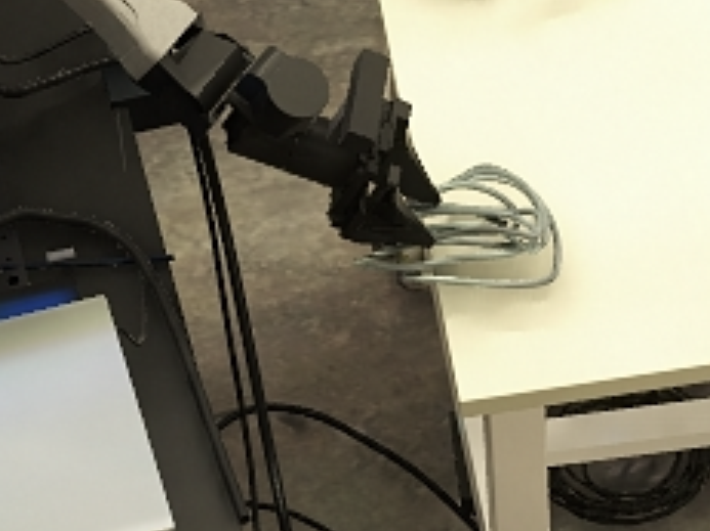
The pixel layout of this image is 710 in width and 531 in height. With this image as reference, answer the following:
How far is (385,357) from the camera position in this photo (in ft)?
15.586

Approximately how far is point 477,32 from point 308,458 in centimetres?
76.8

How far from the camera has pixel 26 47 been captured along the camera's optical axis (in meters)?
4.071

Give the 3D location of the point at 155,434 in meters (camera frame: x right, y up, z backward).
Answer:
(-0.174, -0.147, -3.783)

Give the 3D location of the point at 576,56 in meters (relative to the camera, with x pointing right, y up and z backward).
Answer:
(0.205, 0.193, -4.028)

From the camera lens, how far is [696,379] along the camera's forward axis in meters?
3.812

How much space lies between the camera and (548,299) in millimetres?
3854

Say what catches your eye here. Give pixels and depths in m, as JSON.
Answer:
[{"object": "coiled grey cable", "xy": [459, 182], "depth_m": 3.876}, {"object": "silver laptop", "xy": [29, 465], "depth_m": 3.597}]

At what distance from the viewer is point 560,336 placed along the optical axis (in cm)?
382.7

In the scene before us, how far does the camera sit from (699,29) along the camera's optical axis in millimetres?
4041

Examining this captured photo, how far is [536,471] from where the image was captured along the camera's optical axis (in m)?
3.890

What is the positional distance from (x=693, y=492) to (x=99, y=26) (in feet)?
3.654

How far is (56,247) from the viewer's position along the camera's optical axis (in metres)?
3.919

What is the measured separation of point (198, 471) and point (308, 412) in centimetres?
94.7
